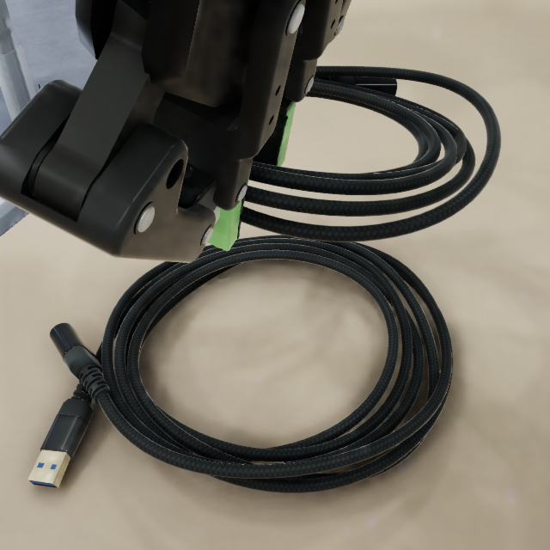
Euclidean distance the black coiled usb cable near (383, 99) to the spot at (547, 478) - 16.5 cm
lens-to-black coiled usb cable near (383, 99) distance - 27.7 cm
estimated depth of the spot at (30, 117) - 10.9 cm
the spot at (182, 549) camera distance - 22.5 cm
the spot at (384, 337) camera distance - 29.8 cm
